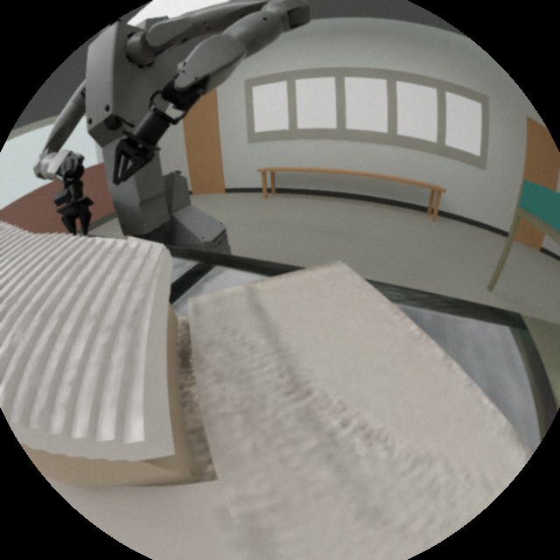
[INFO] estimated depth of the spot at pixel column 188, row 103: 0.27 m.
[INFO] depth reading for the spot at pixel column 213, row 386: 0.10 m.
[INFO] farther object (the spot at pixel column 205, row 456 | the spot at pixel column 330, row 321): The spot at pixel column 330, row 321.
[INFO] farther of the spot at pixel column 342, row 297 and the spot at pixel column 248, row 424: The spot at pixel column 342, row 297.
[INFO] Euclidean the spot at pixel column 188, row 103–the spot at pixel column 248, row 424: 0.47 m.
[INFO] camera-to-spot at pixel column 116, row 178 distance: 0.29 m.
